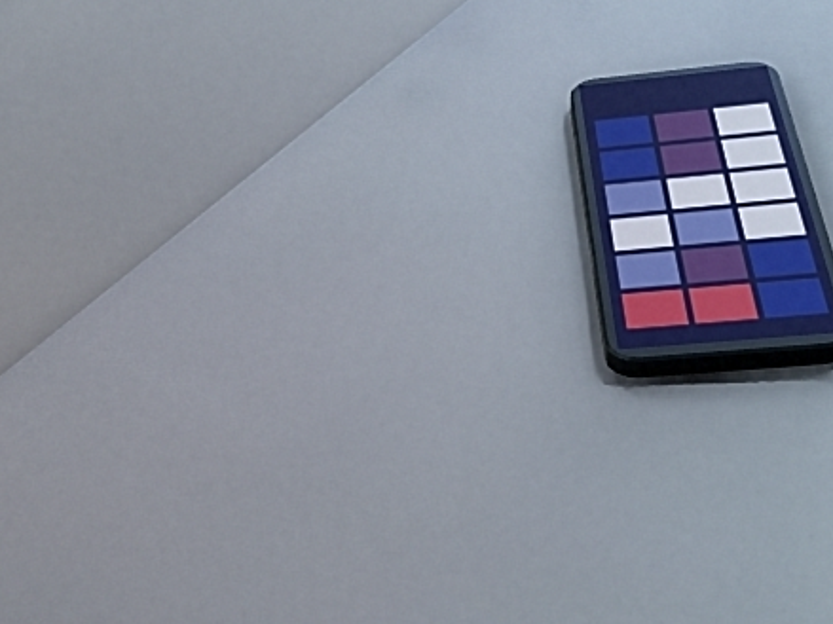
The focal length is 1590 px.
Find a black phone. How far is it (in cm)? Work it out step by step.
Pixel: (735, 293)
Opposite edges: (588, 238), (819, 206)
Size in the image = sqrt((819 - 588)^2 + (238 - 206)^2) = 233 px
Actual size: about 7.6 cm
Depth = focal length * actual size / size in the image = 1590 * 7.6 / 233 = 51.9 cm
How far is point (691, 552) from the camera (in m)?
0.453
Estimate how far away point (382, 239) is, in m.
0.577
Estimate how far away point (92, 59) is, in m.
0.712
